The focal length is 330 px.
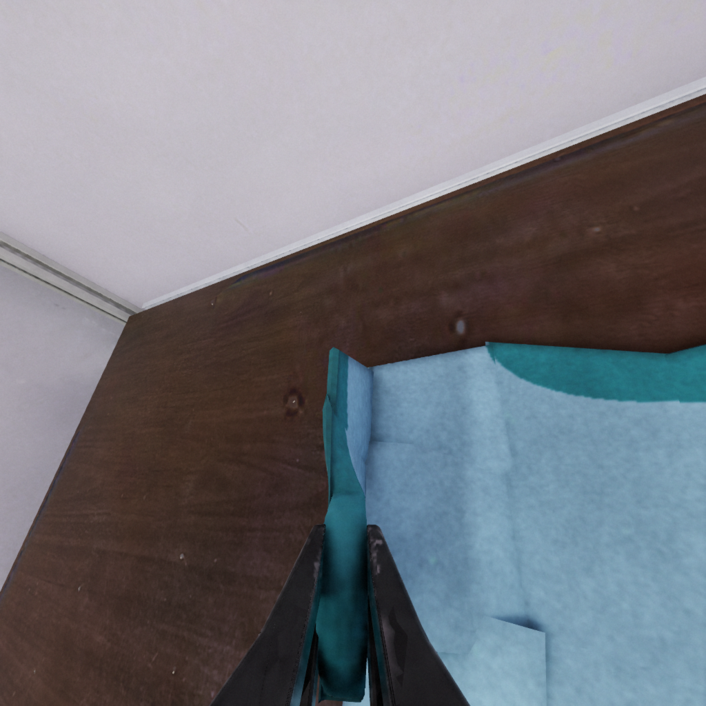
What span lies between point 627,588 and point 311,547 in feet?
0.43

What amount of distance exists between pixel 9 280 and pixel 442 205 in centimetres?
57.3

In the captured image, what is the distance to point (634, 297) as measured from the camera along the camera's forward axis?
17.3cm

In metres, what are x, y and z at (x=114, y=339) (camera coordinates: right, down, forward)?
(-0.401, -0.023, 0.547)

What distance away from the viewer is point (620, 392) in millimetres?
153

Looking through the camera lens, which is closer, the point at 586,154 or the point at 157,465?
the point at 586,154

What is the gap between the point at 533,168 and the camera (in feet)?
0.80

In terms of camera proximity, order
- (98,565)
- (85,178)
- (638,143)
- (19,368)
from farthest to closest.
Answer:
1. (19,368)
2. (85,178)
3. (98,565)
4. (638,143)

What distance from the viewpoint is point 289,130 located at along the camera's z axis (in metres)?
0.28

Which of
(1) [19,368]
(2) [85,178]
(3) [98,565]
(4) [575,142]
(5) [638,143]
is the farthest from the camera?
(1) [19,368]

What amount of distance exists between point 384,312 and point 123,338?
43.7 centimetres

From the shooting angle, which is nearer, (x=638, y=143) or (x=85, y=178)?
(x=638, y=143)

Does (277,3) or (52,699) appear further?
(52,699)

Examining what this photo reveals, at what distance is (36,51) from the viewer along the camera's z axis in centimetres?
24.7

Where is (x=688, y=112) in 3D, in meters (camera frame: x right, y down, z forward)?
(0.210, -0.150, 0.203)

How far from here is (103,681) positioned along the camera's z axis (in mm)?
232

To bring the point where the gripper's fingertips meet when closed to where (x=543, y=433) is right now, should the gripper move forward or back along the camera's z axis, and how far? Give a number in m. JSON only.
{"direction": "forward", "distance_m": 0.071}

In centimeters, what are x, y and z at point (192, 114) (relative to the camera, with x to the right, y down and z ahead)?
(-13.7, -20.3, 27.7)

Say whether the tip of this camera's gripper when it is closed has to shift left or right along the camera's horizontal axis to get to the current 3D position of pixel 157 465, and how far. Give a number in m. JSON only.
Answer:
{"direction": "left", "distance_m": 0.186}

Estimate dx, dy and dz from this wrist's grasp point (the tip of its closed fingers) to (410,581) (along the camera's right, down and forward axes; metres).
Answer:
(0.027, 0.046, 0.049)

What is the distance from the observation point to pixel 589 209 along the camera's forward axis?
8.18 inches

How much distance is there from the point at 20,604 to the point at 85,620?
0.411ft

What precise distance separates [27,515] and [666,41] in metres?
0.78

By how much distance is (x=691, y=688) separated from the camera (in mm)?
108

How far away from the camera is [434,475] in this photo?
0.16m

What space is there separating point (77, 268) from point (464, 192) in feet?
1.78

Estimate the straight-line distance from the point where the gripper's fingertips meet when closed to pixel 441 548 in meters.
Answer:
0.08
